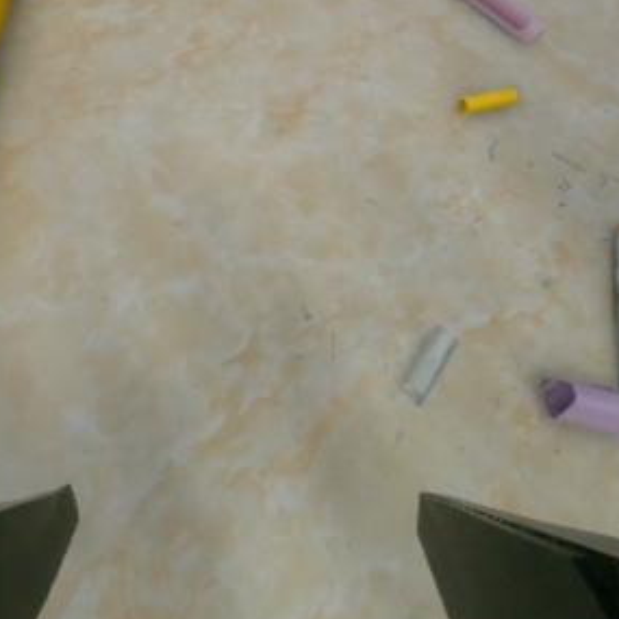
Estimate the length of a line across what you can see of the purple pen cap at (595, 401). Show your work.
True size ≈ 2.4 cm
Edges: (590, 427), (599, 384)
Apparent size = √((599 − 590)² + (427 − 384)²) = 44 px
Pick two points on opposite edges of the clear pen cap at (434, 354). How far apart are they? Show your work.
True size ≈ 4.1 cm
Edges: (412, 393), (449, 330)
Apparent size = √((449 − 412)² + (393 − 330)²) = 73 px
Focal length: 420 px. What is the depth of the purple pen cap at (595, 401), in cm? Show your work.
Depth = focal length × true size / apparent size = 420 × 2.4 / 44 = 22.9 cm
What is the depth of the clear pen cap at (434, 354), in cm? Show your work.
Depth = focal length × true size / apparent size = 420 × 4.1 / 73 = 23.6 cm
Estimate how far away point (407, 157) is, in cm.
30.0
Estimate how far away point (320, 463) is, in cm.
22.0
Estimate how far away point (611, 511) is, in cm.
21.9
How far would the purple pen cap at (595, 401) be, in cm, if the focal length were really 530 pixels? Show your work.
Depth = focal length × true size / apparent size = 530 × 2.4 / 44 = 28.9 cm
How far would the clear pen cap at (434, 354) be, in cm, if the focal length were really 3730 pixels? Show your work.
Depth = focal length × true size / apparent size = 3730 × 4.1 / 73 = 209.5 cm
